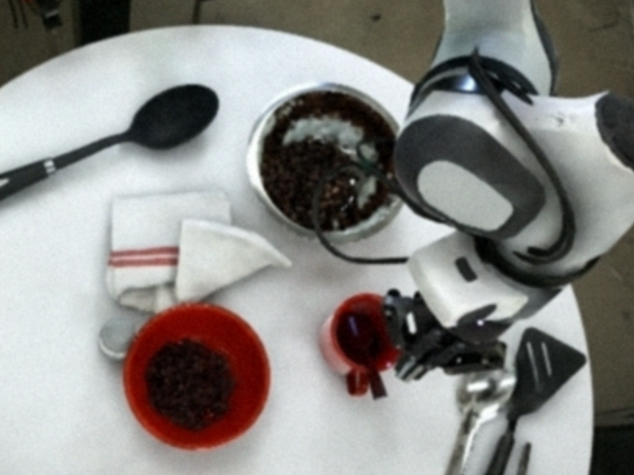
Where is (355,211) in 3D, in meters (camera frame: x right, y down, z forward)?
(0.047, -0.032, 1.063)

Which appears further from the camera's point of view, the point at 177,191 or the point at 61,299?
the point at 177,191

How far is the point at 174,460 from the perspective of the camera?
944mm

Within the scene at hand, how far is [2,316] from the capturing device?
93.6 cm

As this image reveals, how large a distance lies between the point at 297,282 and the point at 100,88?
34.0 cm

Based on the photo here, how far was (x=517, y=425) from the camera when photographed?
106.1 centimetres

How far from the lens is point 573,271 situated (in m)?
0.644

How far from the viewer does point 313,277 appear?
1042mm

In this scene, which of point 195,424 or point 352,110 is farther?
point 352,110

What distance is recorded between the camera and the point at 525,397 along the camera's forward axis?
41.56 inches

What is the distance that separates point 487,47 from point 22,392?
2.040 ft

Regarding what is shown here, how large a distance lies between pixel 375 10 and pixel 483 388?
1203mm

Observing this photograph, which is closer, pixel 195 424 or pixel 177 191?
pixel 195 424

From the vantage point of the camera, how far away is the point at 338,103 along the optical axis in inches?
41.32

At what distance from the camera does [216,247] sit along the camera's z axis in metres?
0.964

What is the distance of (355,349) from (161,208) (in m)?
0.290

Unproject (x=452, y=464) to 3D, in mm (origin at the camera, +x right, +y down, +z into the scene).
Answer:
(164, 277, 1022)
